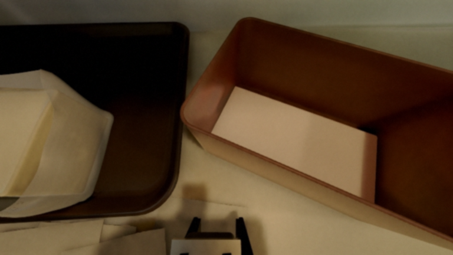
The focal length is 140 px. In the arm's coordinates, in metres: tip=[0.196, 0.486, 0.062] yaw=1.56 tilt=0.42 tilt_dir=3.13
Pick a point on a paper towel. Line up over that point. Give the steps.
Paper towel: at (112, 229)
Going straight down, the gripper lands at: (219, 225)
Error right in the image ≈ -0.114 m
Error up in the image ≈ -0.005 m
Image right, in the arm's axes = (cos(yaw), sin(yaw)) = (cos(1.56), sin(1.56)) = (0.011, 1.000)
Image up, in the arm's axes = (-sin(yaw), cos(yaw)) = (-1.000, 0.011)
Move = error right × image right + error up × image up = -0.114 × (0.011, 1.000) + (-0.005) × (-1.000, 0.011) = (0.004, -0.114) m
Goal = tip + move = (0.196, 0.486) + (0.004, -0.114) = (0.200, 0.372) m
Length of the move = √(0.004² + (-0.114)²) = 0.114 m
Already lined up (within 0.02 m)? 0.114 ≥ 0.02, so no
